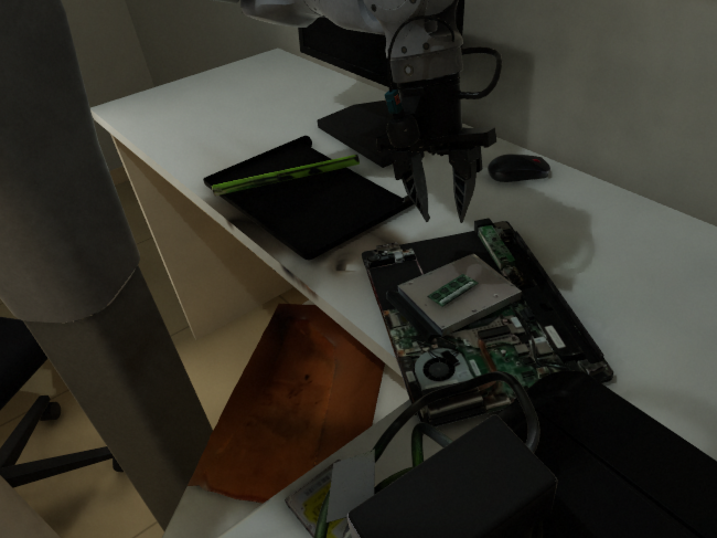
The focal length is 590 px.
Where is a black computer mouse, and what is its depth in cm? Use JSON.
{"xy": [504, 170], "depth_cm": 102.3}
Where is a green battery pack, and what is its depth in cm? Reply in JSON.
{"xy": [293, 171], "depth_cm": 105.7}
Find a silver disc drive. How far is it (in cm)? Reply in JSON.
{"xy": [470, 307], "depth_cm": 74.9}
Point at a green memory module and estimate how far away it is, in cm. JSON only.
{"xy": [460, 281], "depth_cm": 78.2}
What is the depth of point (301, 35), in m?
1.191
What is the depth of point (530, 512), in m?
0.335
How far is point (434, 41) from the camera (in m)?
0.588
